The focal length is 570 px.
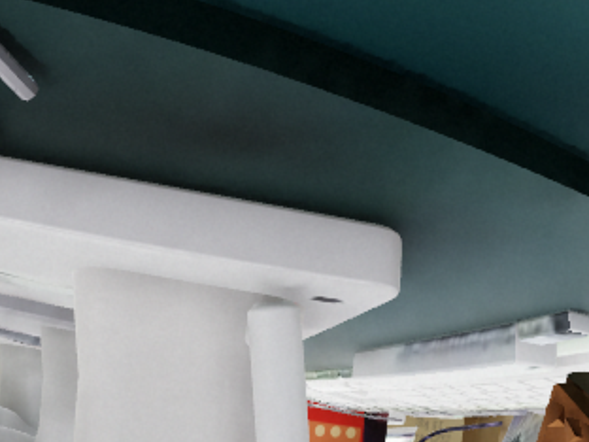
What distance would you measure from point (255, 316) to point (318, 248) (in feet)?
0.067

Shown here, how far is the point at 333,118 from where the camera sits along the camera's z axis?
0.096 meters

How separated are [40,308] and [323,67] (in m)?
0.217

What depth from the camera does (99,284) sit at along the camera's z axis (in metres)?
0.132

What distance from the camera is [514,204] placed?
0.122 metres

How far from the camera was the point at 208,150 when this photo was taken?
4.38 inches

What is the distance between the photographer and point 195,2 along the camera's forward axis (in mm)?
82

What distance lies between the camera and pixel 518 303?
20.4 cm

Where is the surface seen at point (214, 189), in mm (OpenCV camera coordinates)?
(-18, -7, 130)

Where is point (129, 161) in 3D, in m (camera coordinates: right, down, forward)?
(-0.035, -0.013, 0.119)

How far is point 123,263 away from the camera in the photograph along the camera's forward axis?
0.413 feet

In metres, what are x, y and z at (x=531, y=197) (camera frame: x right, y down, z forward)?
(0.052, -0.005, 0.118)

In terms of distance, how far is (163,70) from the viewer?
0.283 ft

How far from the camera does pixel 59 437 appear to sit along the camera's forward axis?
0.838ft
